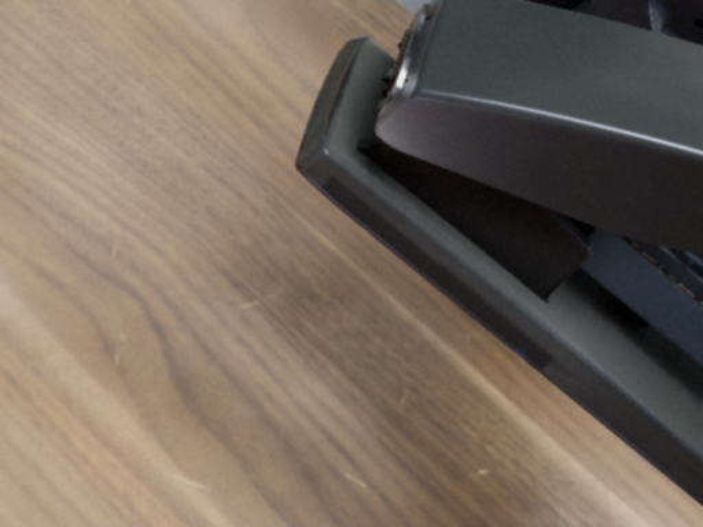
Tell me the distance between the camera and the point at (525, 265). 0.277 metres.
quick q: the point at (585, 364) under 0.36 metres from the cam? Yes.
What's the range from the camera to the point at (47, 461)? 0.493 metres.
What's the z-distance of the point at (453, 431) from the camera? 0.494 metres.
depth from camera for the point at (413, 406) 0.500 metres.
I'm wondering how far the point at (413, 406) is from the point at (525, 265). 0.229 metres.
camera to the point at (100, 277) distance pls 0.531 metres.
What's the distance to the point at (240, 320) from the camera position? 0.520 metres.
